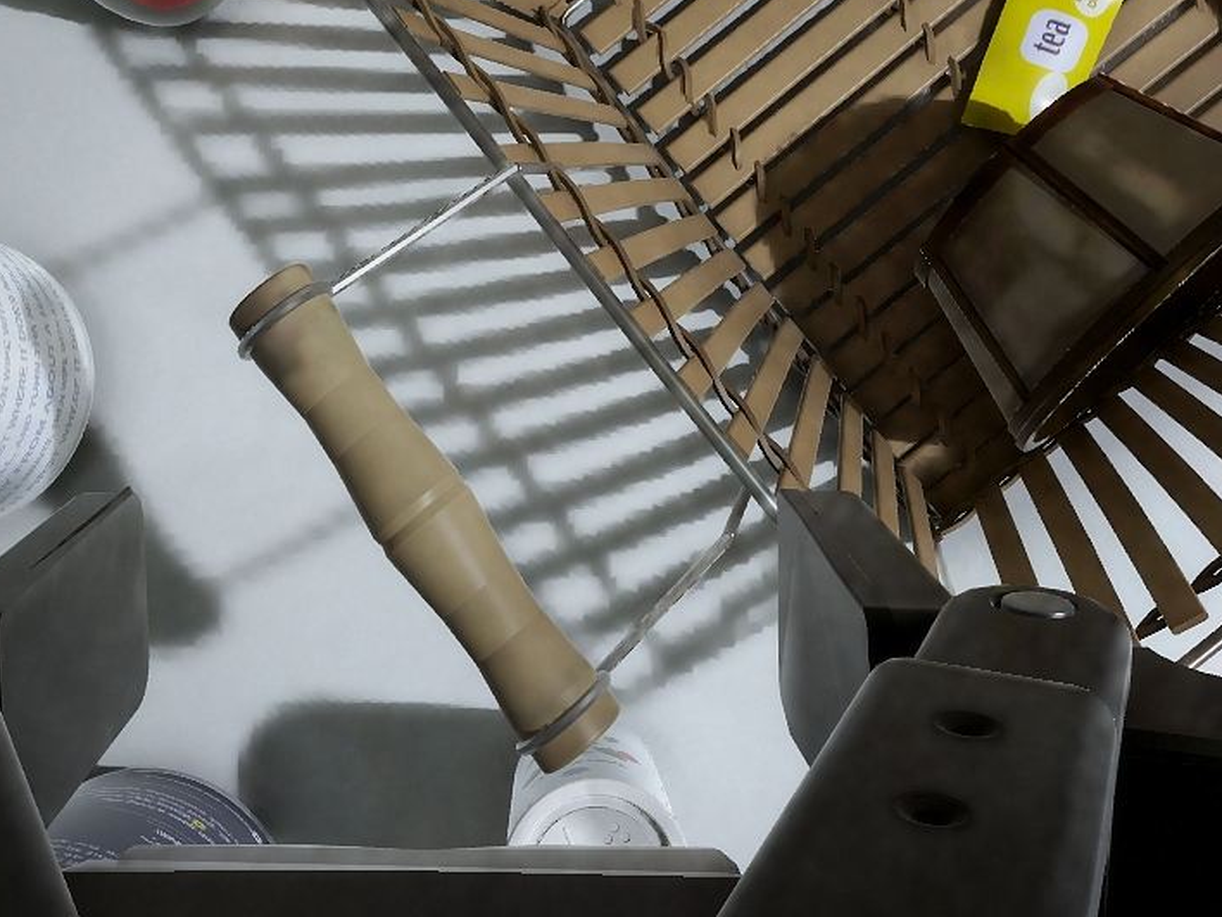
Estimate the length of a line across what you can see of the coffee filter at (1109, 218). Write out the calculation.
Actual span ≈ 7.6 cm
Edge pixels: (970, 358), (1204, 123)
Span in the image = √((1204 - 970)² + (358 - 123)²) = 332 px
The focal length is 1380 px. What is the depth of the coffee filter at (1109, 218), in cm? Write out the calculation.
Distance = focal length × actual span / span in the image = 1380 × 7.6 / 332 = 31.6 cm
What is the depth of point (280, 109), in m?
0.403
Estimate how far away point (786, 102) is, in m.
0.397
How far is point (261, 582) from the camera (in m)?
0.393
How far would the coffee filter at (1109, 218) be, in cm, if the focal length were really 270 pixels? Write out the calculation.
Distance = focal length × actual span / span in the image = 270 × 7.6 / 332 = 6.2 cm
